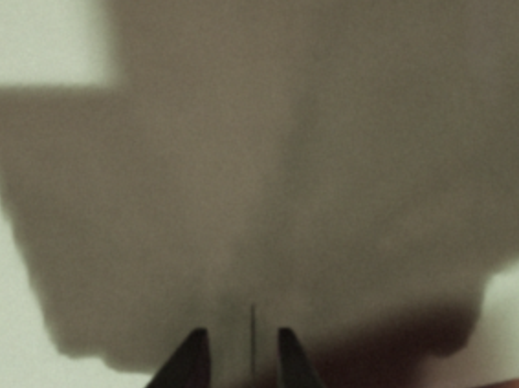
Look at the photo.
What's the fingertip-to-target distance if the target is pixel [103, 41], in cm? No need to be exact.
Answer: About 7 centimeters.
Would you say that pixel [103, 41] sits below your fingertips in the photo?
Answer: No.
